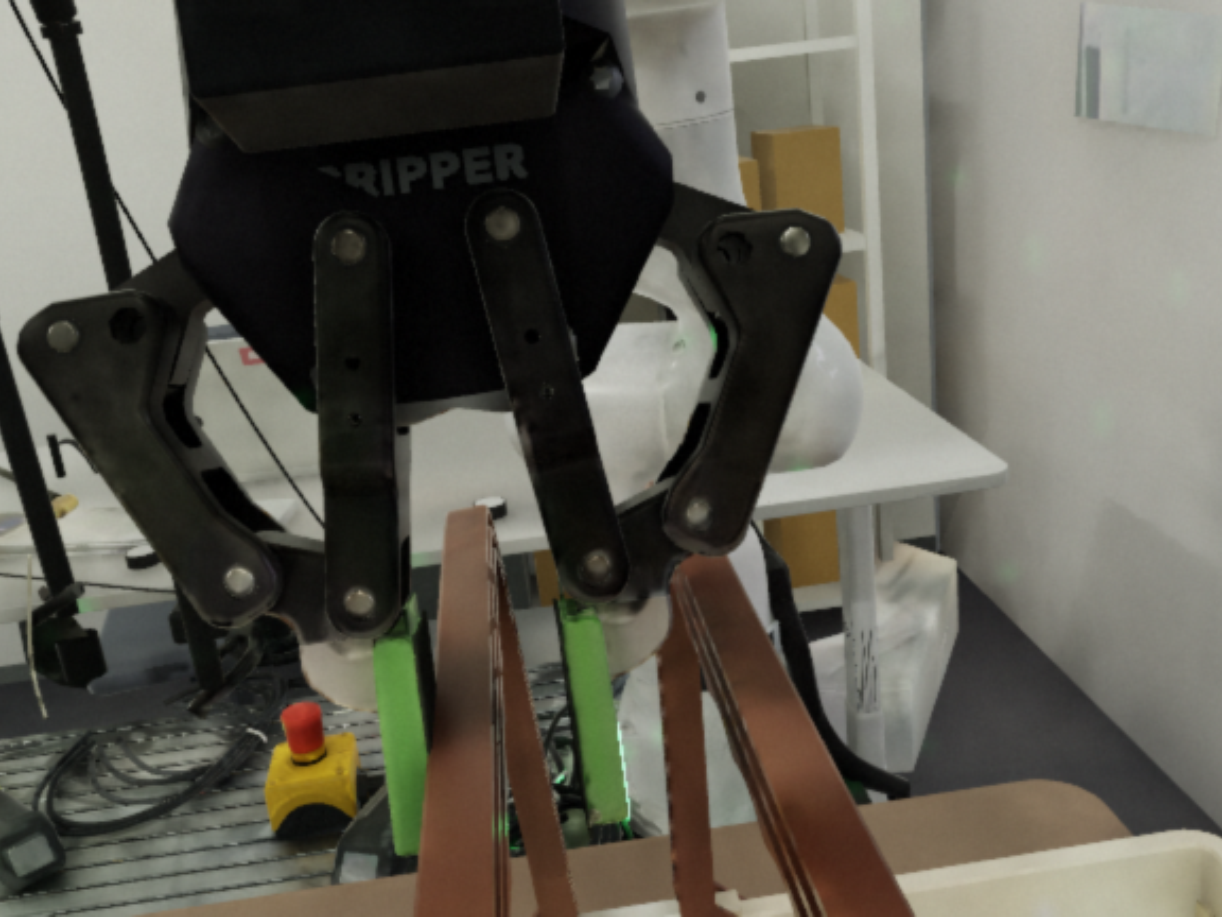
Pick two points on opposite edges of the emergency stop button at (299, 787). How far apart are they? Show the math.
Real size: about 10.1 cm
Edge pixels: (270, 823), (346, 732)
Apparent size = sqrt((346 - 270)^2 + (823 - 732)^2) = 119 px
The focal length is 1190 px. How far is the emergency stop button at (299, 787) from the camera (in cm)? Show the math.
Distance from the camera = focal length * real size / apparent size = 1190 * 10.1 / 119 = 101.0 cm
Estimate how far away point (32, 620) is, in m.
1.250
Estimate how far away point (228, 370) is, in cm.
149.6
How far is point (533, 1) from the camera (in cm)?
15.1
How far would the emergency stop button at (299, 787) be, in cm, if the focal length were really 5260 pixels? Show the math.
Distance from the camera = focal length * real size / apparent size = 5260 * 10.1 / 119 = 446.4 cm
